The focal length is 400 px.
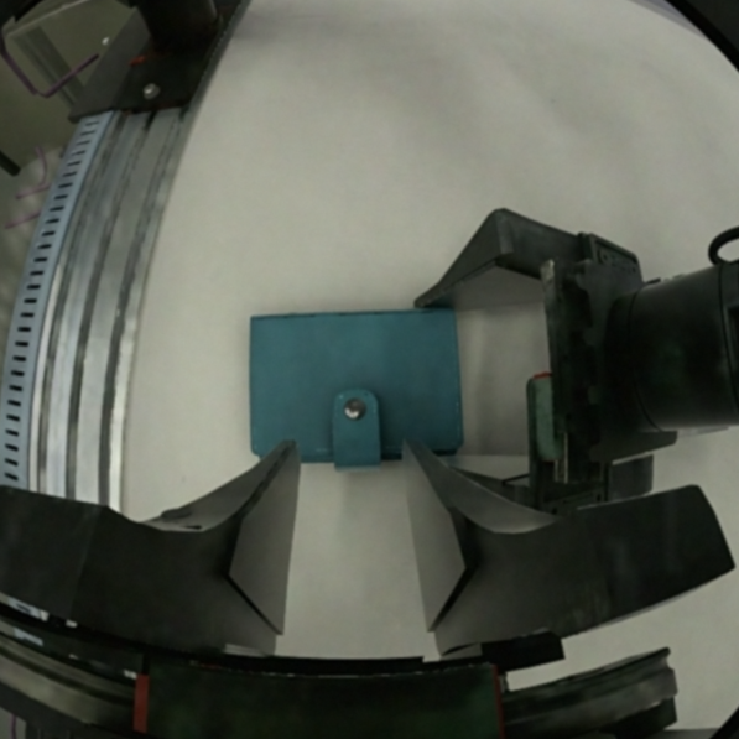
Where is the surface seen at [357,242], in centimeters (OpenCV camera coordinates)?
(-0.7, -7.4, 22.6)

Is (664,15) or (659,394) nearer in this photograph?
(659,394)

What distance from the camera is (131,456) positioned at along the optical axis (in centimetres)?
20.7

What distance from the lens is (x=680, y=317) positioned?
99 mm

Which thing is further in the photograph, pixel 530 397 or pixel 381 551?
pixel 381 551

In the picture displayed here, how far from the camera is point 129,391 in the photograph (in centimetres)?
21.2

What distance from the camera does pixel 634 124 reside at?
248mm

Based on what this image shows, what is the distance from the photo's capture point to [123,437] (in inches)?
8.34

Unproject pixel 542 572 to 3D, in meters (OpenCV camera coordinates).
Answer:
(0.022, 0.026, 0.044)

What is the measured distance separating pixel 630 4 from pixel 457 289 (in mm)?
547

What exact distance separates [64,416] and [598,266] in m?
0.31

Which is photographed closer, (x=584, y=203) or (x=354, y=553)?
(x=354, y=553)

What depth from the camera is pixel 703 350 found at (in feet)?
0.30

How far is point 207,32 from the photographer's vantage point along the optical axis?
0.24 m

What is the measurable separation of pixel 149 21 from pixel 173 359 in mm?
288

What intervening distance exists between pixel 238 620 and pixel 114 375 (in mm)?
211

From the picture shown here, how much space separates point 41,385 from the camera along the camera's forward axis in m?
0.21

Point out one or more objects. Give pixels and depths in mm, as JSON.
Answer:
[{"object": "teal card holder", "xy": [358, 360], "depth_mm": 197}]
